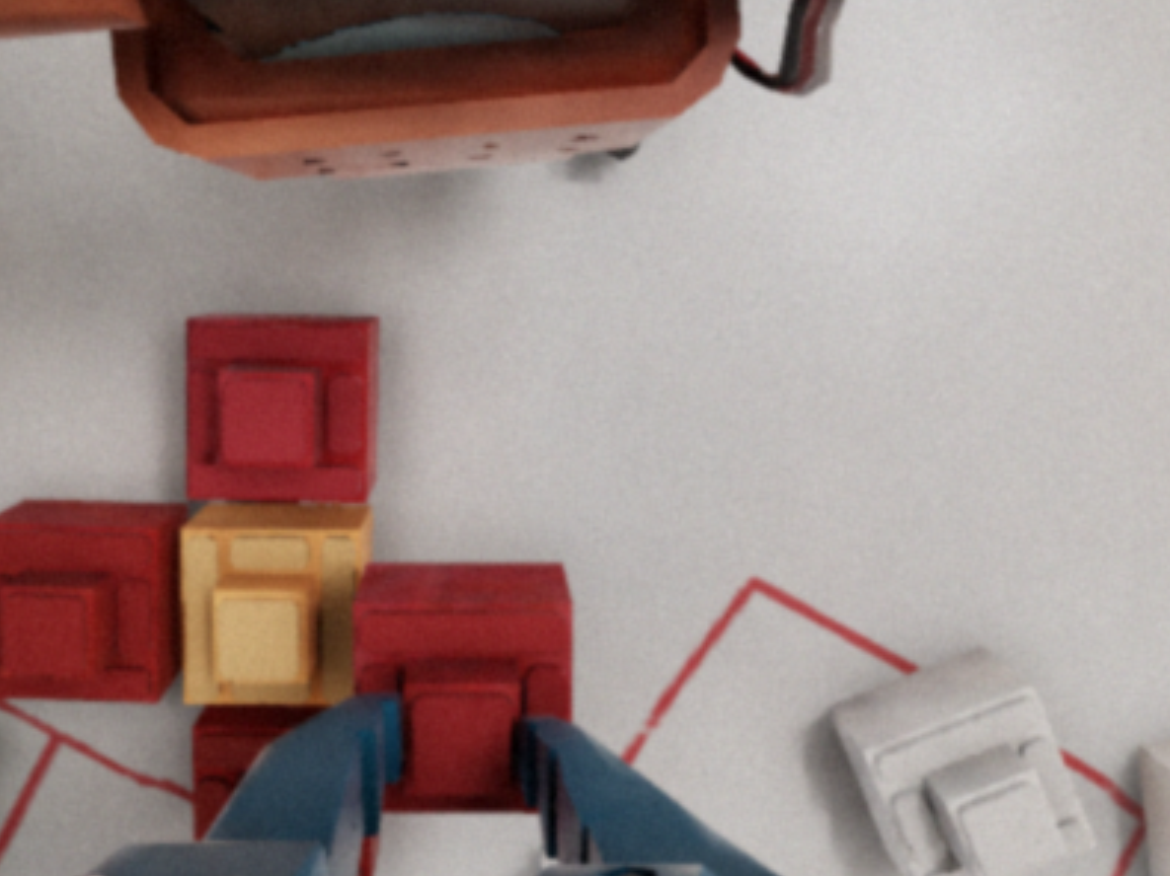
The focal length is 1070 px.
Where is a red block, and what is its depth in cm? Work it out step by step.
Position in the image: (259, 403)
Opposite edges: (186, 408), (378, 408)
Span in pixels = 378 - 186 = 192 px
True span ≈ 3.4 cm
Distance = focal length * true span / span in pixels = 1070 * 3.4 / 192 = 18.9 cm
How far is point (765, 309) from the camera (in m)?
0.203
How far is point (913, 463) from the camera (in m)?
0.204
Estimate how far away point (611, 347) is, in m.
0.204
